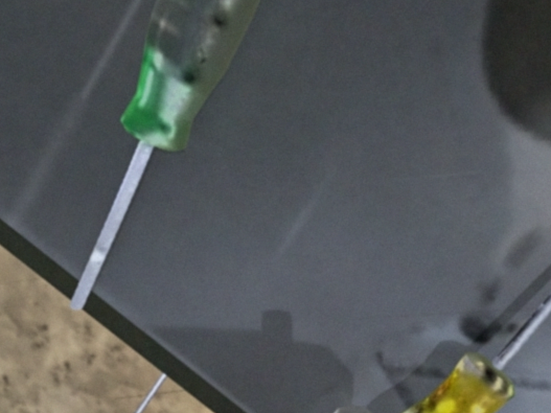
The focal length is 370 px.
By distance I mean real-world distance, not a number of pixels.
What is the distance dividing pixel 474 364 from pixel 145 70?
19.1cm

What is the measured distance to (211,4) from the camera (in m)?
0.162

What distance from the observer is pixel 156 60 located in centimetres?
17.2

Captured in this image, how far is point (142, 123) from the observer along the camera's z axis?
0.590 feet

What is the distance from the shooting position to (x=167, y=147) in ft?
0.611

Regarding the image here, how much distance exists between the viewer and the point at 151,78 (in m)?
0.176

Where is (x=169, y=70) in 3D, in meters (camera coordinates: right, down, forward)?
(-0.038, -0.053, 0.172)

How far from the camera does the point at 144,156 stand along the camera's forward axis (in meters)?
0.195

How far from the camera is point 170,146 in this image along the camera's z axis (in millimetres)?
185

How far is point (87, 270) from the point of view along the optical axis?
0.214 meters

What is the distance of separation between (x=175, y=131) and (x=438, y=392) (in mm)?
172

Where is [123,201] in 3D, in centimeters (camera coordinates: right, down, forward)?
(-6.7, 0.0, 20.2)
